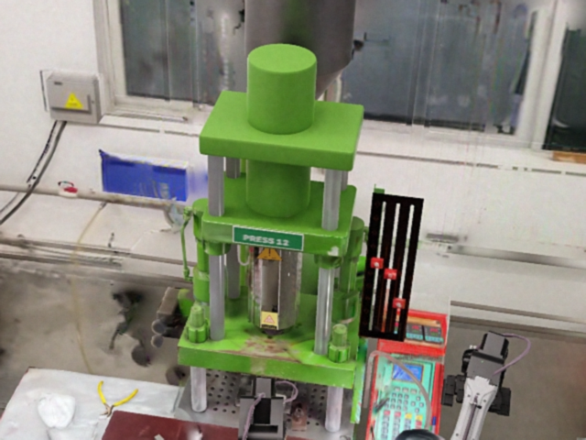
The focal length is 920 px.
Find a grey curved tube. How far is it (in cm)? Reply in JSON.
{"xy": [417, 433], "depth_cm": 213.7}
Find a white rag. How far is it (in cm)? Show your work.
Location: (53, 414)
Endpoints: (37, 408), (75, 414)
Size in the image = sqrt((75 - 37)^2 + (414 - 408)^2) = 38 px
Physical size: about 10.9 cm
Distance = focal length * physical size / size in the image = 920 * 10.9 / 38 = 263.9 cm
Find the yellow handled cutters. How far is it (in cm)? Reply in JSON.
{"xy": [103, 399], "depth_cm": 257.2}
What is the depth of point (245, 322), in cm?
239.6
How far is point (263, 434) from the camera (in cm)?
185.9
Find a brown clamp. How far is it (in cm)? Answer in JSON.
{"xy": [298, 411], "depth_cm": 243.5}
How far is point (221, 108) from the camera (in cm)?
208.7
